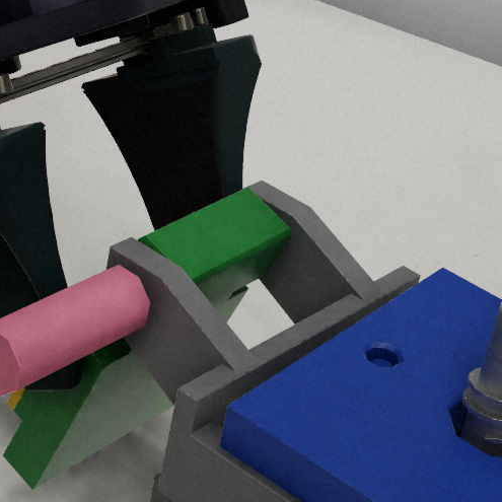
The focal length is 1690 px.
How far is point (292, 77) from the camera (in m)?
0.759
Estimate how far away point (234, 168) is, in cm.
46.9
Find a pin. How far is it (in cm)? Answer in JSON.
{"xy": [71, 311], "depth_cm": 38.6}
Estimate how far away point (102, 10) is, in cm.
42.2
